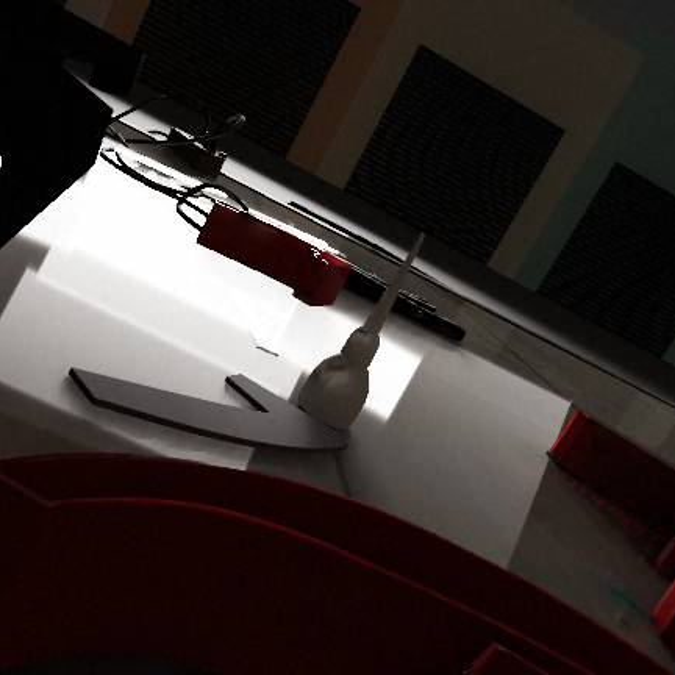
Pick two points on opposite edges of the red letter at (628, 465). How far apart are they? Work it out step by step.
Physical span ~ 4.4 cm
Opposite edges: (609, 496), (642, 445)
Span in pixels = sqrt((642 - 609)**2 + (496 - 445)**2) = 61 px
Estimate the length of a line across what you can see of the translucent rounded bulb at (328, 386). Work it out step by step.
Physical span ~ 3.3 cm
Opposite edges: (309, 375), (363, 406)
Span in pixels = sqrt((363 - 309)**2 + (406 - 375)**2) = 62 px
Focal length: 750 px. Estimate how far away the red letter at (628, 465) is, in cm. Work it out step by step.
Depth = focal length * physical span / span in pixels = 750 * 4.4 / 61 = 54.1 cm
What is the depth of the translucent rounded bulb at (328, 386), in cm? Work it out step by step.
Depth = focal length * physical span / span in pixels = 750 * 3.3 / 62 = 39.9 cm
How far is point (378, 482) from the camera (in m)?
0.36
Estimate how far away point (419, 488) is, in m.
0.38
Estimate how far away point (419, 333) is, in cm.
82.3
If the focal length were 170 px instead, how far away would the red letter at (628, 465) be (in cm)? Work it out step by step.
Depth = focal length * physical span / span in pixels = 170 * 4.4 / 61 = 12.3 cm
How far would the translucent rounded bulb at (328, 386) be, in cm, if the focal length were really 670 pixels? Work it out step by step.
Depth = focal length * physical span / span in pixels = 670 * 3.3 / 62 = 35.7 cm
